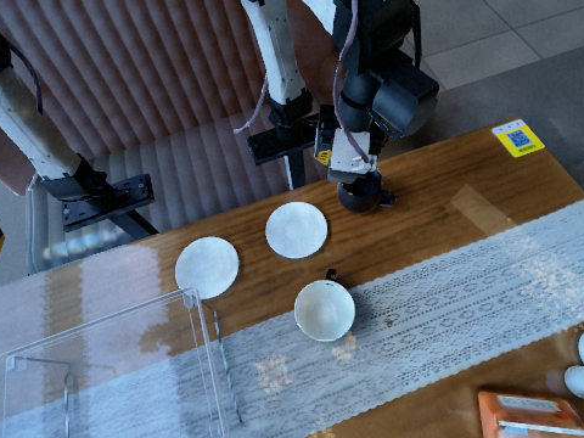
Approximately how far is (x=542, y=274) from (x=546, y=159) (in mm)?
274

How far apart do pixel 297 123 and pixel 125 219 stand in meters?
0.485

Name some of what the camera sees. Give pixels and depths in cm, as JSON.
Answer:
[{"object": "clear acrylic stand", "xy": [132, 348], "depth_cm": 51.6}, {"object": "white saucer", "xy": [201, 267], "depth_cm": 71.3}, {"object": "cup", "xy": [313, 307], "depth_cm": 64.7}]

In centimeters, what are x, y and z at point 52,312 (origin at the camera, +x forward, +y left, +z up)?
(70.4, 48.8, -19.0)

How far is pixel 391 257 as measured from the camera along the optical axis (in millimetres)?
688

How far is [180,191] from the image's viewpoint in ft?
3.997

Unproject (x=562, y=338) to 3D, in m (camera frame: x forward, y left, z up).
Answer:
(0.594, -0.472, -0.209)

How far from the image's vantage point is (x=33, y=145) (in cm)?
59.2

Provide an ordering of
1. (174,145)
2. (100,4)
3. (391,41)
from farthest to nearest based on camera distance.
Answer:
(174,145) > (100,4) > (391,41)

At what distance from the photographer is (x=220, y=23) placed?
1.163 m

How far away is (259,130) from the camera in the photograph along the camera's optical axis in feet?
4.235

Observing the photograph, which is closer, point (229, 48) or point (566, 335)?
point (566, 335)

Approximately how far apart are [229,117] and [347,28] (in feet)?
3.378

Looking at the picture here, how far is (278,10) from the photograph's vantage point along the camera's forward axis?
0.558 m

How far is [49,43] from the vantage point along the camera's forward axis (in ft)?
3.561

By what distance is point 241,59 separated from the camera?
4.124 ft

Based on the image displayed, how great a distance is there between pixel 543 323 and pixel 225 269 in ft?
1.958

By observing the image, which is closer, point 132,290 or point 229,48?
point 132,290
